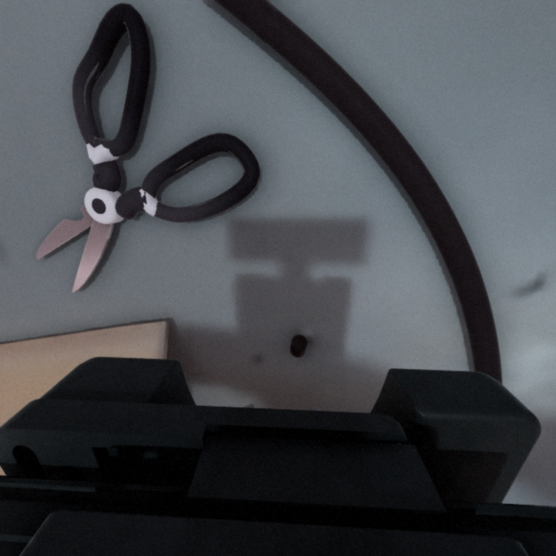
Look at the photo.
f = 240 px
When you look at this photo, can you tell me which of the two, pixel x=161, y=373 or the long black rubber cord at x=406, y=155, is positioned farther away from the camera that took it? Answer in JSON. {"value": "long black rubber cord at x=406, y=155"}
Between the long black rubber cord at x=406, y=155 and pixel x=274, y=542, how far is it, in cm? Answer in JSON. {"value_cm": 16}
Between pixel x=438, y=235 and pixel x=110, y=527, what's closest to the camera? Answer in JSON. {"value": "pixel x=110, y=527"}
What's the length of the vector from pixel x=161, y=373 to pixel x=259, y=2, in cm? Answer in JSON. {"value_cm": 17}
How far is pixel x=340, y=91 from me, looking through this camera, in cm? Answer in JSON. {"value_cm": 13}
